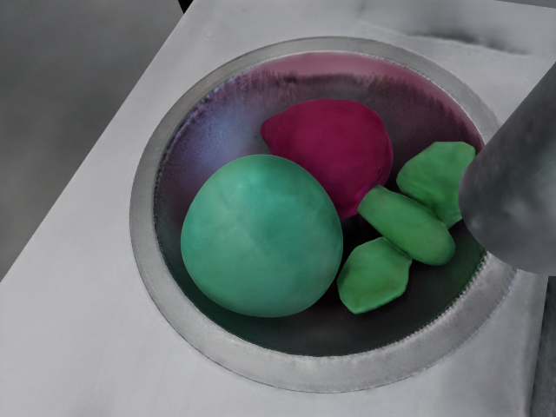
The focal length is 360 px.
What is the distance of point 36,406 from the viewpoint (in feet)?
0.428

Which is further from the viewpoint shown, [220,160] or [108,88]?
[108,88]

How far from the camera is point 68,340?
139 millimetres

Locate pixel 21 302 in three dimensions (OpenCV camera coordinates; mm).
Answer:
(-107, 39, 148)

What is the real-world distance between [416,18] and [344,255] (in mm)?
128

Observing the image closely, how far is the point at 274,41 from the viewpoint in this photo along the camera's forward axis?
189 millimetres

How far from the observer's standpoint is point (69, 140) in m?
0.775

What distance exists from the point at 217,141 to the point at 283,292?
0.099 meters

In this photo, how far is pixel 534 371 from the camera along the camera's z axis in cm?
11.4

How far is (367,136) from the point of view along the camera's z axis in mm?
156

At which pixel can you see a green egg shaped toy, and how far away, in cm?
(269, 205), 12.1 cm

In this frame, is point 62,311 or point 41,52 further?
point 41,52

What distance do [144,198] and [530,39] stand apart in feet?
0.634

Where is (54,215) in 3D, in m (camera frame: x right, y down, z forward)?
(-0.103, 0.003, 0.163)

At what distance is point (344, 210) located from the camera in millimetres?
166

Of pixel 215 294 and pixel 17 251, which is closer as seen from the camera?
pixel 215 294

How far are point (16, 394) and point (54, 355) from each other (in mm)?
18

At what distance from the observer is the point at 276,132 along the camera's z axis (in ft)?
0.571
